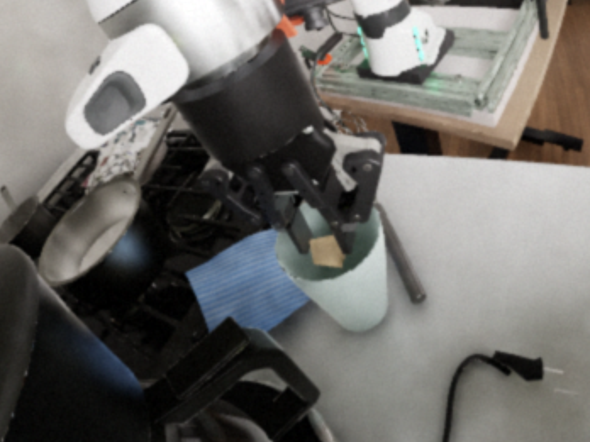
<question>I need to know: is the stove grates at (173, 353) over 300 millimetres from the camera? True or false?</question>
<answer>True.</answer>
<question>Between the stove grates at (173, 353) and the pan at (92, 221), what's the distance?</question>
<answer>About 279 millimetres.</answer>
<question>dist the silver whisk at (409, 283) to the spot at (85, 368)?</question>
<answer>About 311 millimetres.</answer>
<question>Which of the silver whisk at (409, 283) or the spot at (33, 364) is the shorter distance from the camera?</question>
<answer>The spot at (33, 364).</answer>
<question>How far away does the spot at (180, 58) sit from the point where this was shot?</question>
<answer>About 147 millimetres.</answer>
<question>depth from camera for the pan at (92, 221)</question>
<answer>About 543 millimetres.</answer>
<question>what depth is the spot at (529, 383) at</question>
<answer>About 272 millimetres.</answer>
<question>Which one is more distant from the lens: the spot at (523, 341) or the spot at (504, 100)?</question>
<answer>The spot at (504, 100).</answer>
